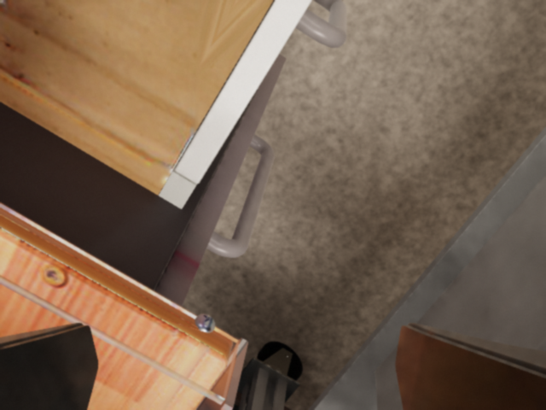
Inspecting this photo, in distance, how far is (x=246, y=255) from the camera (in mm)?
808

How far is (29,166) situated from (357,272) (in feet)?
1.948

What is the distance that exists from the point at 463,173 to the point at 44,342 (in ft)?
2.256

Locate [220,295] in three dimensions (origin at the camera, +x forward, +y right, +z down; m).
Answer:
(0.835, -0.067, 0.115)

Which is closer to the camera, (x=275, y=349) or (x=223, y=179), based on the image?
(x=223, y=179)

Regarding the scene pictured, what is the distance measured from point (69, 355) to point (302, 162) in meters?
0.650

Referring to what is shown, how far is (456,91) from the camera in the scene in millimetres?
700

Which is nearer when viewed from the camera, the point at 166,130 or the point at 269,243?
the point at 166,130

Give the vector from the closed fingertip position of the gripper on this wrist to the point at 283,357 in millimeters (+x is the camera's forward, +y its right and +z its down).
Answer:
(692, 18, 164)

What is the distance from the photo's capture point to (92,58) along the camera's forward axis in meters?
0.265

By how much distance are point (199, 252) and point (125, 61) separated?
0.085 metres

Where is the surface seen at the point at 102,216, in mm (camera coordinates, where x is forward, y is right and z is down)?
(251, -65, 4)

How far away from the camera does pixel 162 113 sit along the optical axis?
0.271 metres

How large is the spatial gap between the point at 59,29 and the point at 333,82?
478 mm

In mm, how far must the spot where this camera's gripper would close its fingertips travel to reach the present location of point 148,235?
141

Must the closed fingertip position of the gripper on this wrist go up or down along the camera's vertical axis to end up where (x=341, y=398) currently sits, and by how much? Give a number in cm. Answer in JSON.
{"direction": "down", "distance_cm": 16.4}

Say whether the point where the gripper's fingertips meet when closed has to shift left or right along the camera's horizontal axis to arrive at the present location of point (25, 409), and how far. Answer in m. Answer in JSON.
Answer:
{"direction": "left", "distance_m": 0.030}

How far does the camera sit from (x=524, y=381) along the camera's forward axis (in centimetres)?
6.7

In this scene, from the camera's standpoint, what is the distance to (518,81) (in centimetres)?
69.0

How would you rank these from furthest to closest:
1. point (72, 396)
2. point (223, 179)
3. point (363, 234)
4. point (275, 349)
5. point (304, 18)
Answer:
point (275, 349) → point (363, 234) → point (223, 179) → point (304, 18) → point (72, 396)

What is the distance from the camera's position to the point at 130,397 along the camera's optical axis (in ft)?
0.757

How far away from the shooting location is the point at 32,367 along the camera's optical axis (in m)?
0.094

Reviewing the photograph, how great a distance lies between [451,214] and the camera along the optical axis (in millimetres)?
758

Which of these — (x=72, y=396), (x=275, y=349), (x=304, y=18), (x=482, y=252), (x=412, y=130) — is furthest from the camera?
(x=275, y=349)

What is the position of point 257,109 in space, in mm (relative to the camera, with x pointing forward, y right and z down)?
(487, -12, -71)

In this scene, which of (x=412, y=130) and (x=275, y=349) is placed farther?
(x=275, y=349)

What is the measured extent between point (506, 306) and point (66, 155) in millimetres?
339
